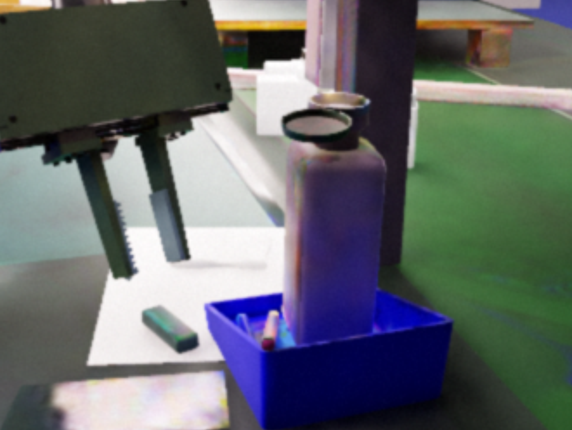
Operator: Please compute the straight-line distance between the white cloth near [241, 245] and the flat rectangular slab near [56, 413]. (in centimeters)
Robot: approximately 22.8 cm
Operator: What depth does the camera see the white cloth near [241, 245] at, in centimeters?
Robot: approximately 66.1 cm
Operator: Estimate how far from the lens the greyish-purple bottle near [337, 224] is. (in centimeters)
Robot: approximately 49.1 cm
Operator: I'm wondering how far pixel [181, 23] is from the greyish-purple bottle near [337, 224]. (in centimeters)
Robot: approximately 17.2 cm
